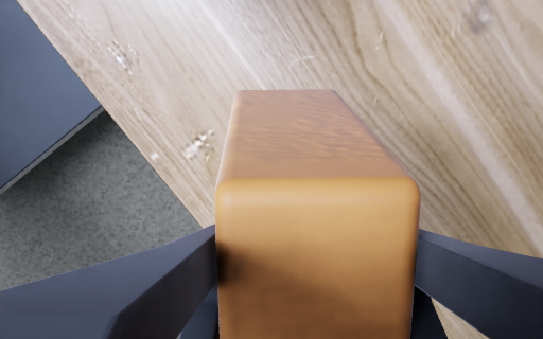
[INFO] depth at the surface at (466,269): 81 millimetres.
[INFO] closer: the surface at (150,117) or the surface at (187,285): The surface at (187,285).
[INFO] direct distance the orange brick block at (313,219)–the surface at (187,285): 28 millimetres.
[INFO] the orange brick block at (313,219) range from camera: 99 millimetres.
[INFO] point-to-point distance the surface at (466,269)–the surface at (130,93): 379 millimetres.
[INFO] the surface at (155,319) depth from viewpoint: 62 millimetres.
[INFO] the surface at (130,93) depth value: 427 millimetres.
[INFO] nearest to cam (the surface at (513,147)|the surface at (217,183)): The surface at (217,183).
